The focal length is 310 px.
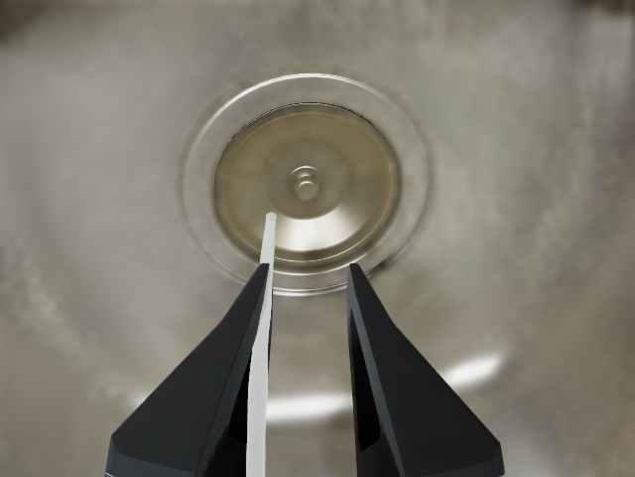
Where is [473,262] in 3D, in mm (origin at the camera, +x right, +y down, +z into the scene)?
(88, 14, 158)

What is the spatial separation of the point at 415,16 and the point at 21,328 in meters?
0.234

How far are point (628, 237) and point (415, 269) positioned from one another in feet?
0.407

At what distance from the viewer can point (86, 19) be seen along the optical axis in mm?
66

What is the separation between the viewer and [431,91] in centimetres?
10.4

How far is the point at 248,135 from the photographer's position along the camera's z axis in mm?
116

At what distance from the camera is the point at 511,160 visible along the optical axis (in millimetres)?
120

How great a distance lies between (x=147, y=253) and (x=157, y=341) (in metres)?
0.070

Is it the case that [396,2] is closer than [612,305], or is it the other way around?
[396,2]

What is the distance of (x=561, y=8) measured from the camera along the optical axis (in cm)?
7.3

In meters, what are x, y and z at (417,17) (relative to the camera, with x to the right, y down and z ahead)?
(0.035, -0.077, 0.084)

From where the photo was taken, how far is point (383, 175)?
0.453 ft

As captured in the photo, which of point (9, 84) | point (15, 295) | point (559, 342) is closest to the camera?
point (9, 84)

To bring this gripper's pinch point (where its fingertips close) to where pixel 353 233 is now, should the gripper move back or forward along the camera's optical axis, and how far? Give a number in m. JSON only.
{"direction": "forward", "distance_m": 0.048}

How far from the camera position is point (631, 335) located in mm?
98

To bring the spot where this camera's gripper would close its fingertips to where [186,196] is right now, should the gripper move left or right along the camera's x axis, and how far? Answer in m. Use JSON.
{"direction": "left", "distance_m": 0.053}

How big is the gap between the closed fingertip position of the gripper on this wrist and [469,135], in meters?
0.088

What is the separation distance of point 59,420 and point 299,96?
22.4cm

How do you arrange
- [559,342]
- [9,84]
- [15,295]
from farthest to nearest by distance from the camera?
[559,342] → [15,295] → [9,84]

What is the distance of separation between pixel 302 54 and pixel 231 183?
0.065 m

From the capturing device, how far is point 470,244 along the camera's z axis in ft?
0.495

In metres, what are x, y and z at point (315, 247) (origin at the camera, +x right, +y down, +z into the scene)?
(-0.001, 0.005, 0.161)

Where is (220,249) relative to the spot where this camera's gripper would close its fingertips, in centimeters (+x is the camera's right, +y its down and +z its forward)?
(-4.3, -0.7, 3.2)

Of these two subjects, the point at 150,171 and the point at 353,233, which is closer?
the point at 150,171

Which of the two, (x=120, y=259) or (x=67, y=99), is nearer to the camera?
(x=67, y=99)

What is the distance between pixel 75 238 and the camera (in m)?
0.115

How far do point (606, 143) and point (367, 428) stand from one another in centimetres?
16.7
